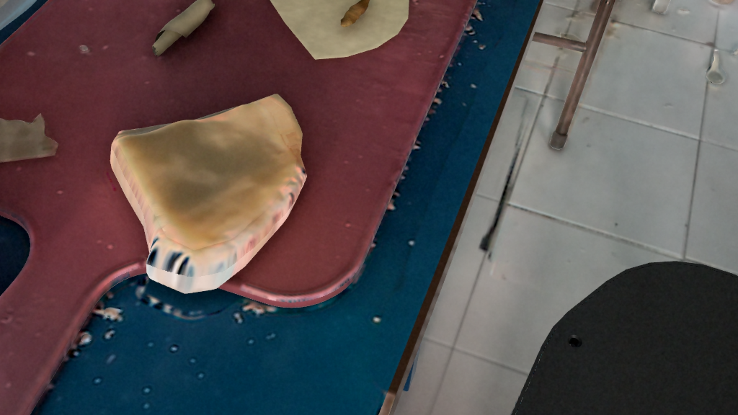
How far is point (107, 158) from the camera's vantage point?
306 mm

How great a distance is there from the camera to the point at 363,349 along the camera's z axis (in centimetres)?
26.3

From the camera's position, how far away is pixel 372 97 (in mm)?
336

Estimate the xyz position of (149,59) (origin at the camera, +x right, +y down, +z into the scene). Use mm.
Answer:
(-100, -68, 345)

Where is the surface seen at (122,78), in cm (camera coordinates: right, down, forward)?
(-11.0, -5.7, 33.6)

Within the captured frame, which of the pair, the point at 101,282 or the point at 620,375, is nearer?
the point at 101,282

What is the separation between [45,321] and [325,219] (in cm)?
10.5

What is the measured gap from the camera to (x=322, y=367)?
25.8cm

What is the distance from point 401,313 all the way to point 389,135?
8.4 centimetres

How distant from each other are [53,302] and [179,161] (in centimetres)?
6.6

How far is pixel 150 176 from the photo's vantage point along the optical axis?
0.276 metres

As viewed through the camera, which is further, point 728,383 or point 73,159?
point 728,383

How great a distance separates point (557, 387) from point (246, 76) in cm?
42.4

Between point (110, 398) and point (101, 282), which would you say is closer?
point (110, 398)

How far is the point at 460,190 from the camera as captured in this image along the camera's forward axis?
0.311m

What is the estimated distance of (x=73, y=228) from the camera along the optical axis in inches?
11.15

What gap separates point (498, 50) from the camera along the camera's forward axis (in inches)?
14.55
